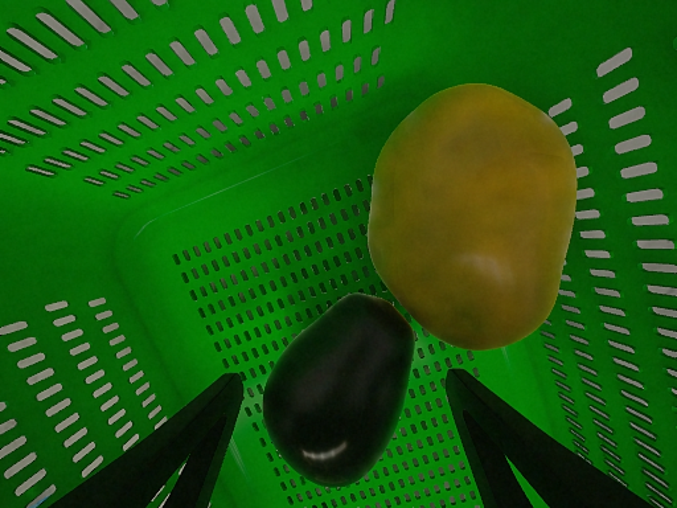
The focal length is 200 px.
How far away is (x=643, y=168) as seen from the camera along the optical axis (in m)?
0.11

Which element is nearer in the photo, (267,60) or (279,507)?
(267,60)

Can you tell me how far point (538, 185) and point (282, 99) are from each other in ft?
0.28

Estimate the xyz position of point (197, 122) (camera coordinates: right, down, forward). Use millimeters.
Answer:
(-52, -48, 74)

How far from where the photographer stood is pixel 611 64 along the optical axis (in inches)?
4.20

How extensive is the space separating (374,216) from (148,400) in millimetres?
189

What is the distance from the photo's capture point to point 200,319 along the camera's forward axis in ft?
0.40

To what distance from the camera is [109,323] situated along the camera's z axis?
10.2 cm

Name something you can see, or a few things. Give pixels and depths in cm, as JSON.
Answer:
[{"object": "dark avocado", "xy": [333, 409], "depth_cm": 6.7}]

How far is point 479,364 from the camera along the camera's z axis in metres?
0.12

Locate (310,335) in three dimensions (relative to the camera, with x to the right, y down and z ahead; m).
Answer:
(-0.012, 0.034, 0.085)

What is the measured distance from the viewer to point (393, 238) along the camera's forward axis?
7.1 cm

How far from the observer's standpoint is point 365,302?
0.08 meters

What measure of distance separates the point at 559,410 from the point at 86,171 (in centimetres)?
24.2

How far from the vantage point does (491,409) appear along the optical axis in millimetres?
64

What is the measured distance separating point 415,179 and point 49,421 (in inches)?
6.31

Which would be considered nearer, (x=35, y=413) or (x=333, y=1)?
(x=333, y=1)

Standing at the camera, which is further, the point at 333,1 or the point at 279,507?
the point at 279,507
